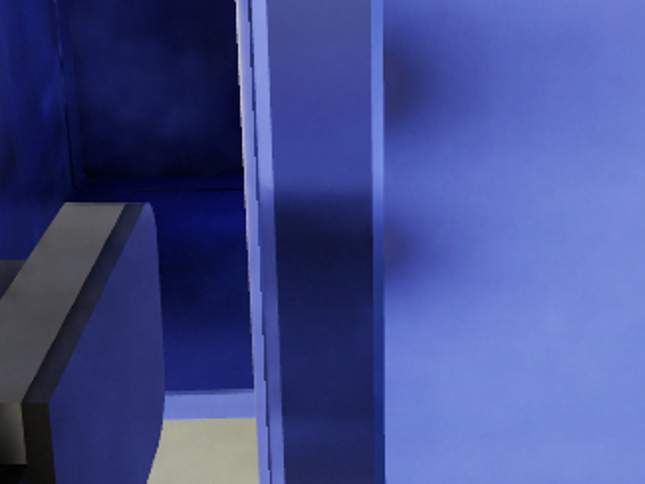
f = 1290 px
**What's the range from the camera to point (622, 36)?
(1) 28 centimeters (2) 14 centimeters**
(1) 28 centimeters

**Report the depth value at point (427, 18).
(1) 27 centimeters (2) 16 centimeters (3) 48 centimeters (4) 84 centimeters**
(1) 27 centimeters

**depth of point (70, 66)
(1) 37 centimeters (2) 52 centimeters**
(2) 52 centimeters

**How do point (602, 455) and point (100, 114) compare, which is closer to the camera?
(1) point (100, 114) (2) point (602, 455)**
(2) point (602, 455)

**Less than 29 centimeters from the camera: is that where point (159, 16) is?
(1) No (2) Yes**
(1) No

